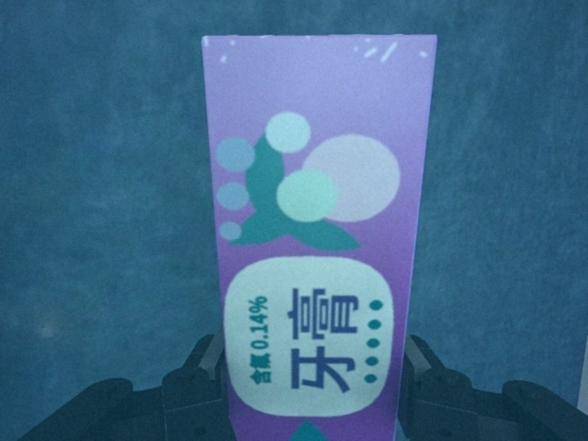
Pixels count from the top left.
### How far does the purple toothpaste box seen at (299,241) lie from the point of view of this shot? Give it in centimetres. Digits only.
10.0

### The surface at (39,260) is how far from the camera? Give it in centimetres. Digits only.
25.8

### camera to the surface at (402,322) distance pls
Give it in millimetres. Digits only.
108

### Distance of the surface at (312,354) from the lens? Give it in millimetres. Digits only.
112

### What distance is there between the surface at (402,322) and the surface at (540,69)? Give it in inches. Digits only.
17.1

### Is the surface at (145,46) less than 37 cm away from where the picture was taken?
Yes

